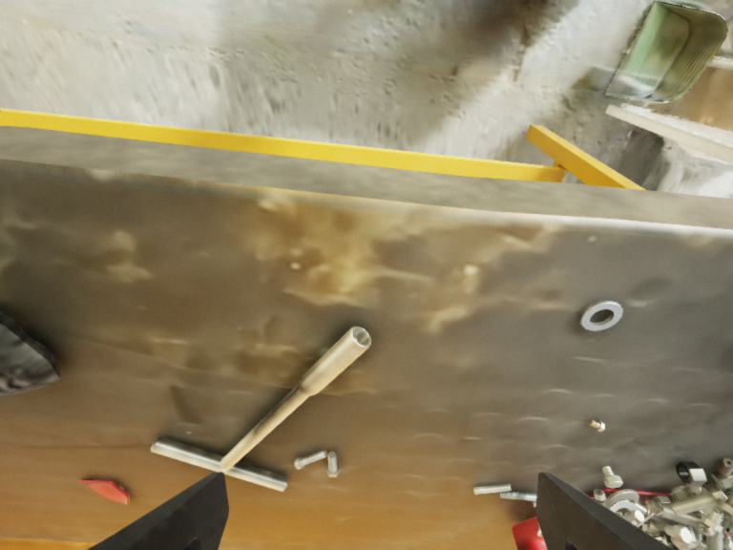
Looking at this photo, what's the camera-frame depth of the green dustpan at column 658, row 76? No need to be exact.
97 centimeters.
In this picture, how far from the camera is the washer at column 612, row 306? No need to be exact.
15 centimeters.
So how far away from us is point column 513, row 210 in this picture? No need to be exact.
13 centimeters.
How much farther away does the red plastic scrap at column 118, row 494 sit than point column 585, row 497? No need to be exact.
20 centimeters.
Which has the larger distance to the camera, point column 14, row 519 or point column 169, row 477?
Point column 14, row 519.
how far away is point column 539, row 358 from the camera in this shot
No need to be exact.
18 centimeters.
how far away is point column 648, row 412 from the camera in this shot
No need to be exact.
21 centimeters.
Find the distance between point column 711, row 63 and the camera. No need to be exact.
87 centimeters.
